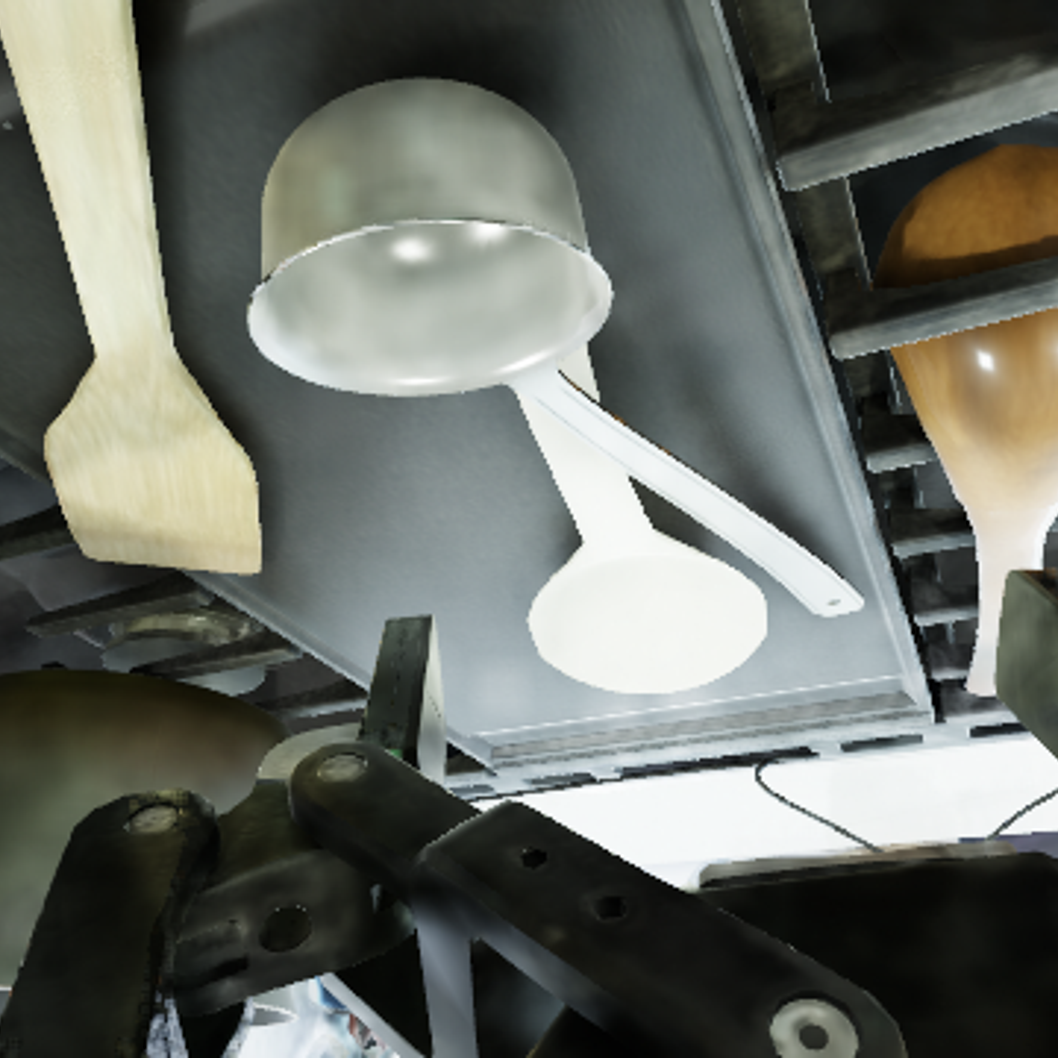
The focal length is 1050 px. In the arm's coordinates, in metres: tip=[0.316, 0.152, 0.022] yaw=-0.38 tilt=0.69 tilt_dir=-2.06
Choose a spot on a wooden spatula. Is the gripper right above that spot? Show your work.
Wooden spatula: pixel (151, 415)
Where the gripper would land: (667, 182)
Offset right in the image ≈ -0.134 m
Offset up in the image ≈ -0.074 m
Image right, in the arm's axes = (cos(yaw), sin(yaw)) = (cos(-0.38), sin(-0.38)) = (0.929, -0.371)
Image up, in the arm's axes = (-sin(yaw), cos(yaw)) = (0.371, 0.929)
Move = offset right · image right + offset up · image up = -0.134 · (0.929, -0.371) + (-0.074) · (0.371, 0.929) = (-0.152, -0.019) m
New position = tip + move = (0.316, 0.152) + (-0.152, -0.019) = (0.164, 0.133) m
Length of the move = √((-0.152)² + (-0.019)²) = 0.153 m
Lined up (within 0.02 m)? 0.153 ≥ 0.02, so no
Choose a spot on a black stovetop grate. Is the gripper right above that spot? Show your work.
Black stovetop grate: pixel (968, 104)
Where the gripper would land: (667, 182)
Offset right in the image ≈ 0.054 m
Offset up in the image ≈ 0.023 m
Image right, in the arm's axes = (cos(yaw), sin(yaw)) = (cos(-0.38), sin(-0.38)) = (0.929, -0.371)
Image up, in the arm's axes = (-sin(yaw), cos(yaw)) = (0.371, 0.929)
Move = offset right · image right + offset up · image up = 0.054 · (0.929, -0.371) + 0.023 · (0.371, 0.929) = (0.059, 0.001) m
New position = tip + move = (0.316, 0.152) + (0.059, 0.001) = (0.375, 0.153) m
Length of the move = √(0.059² + 0.001²) = 0.059 m
Lined up (within 0.02 m)? 0.059 ≥ 0.02, so no
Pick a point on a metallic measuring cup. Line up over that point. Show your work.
Metallic measuring cup: pixel (407, 271)
Where the gripper would land: (667, 182)
Offset right in the image ≈ -0.056 m
Offset up in the image ≈ -0.015 m
Image right, in the arm's axes = (cos(yaw), sin(yaw)) = (cos(-0.38), sin(-0.38)) = (0.929, -0.371)
Image up, in the arm's axes = (-sin(yaw), cos(yaw)) = (0.371, 0.929)
Move = offset right · image right + offset up · image up = -0.056 · (0.929, -0.371) + (-0.015) · (0.371, 0.929) = (-0.058, 0.007) m
New position = tip + move = (0.316, 0.152) + (-0.058, 0.007) = (0.258, 0.159) m
Length of the move = √((-0.058)² + 0.007²) = 0.058 m
Lined up before moving (within 0.02 m)? 0.058 ≥ 0.02, so no
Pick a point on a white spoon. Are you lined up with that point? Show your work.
White spoon: pixel (662, 627)
Where the gripper would land: (667, 182)
Offset right in the image ≈ 0.016 m
Offset up in the image ≈ -0.193 m
Image right, in the arm's axes = (cos(yaw), sin(yaw)) = (cos(-0.38), sin(-0.38)) = (0.929, -0.371)
Image up, in the arm's axes = (-sin(yaw), cos(yaw)) = (0.371, 0.929)
Move = offset right · image right + offset up · image up = 0.016 · (0.929, -0.371) + (-0.193) · (0.371, 0.929) = (-0.057, -0.185) m
New position = tip + move = (0.316, 0.152) + (-0.057, -0.185) = (0.259, -0.033) m
Length of the move = √((-0.057)² + (-0.185)²) = 0.194 m
Lined up (within 0.02 m)? 0.194 ≥ 0.02, so no
